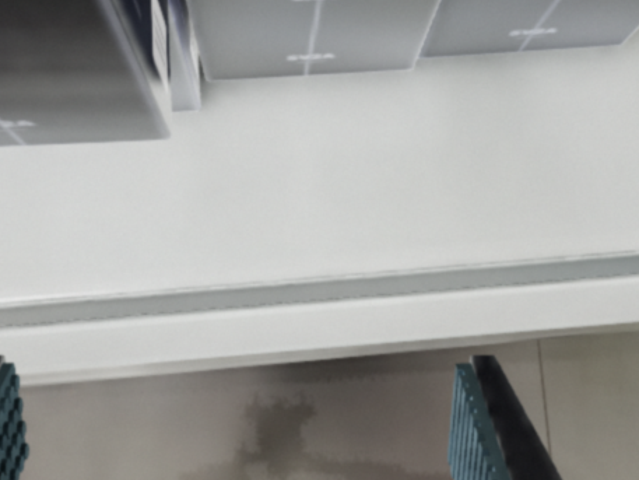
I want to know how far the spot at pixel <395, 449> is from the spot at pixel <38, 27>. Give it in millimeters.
987 mm

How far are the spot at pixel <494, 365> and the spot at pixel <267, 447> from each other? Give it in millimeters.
945 mm

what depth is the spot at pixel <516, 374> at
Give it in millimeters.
1126 mm

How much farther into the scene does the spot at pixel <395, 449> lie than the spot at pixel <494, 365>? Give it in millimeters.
922 mm

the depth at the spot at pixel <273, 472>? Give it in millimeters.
1100 mm

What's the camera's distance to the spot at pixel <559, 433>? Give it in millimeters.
1118 mm

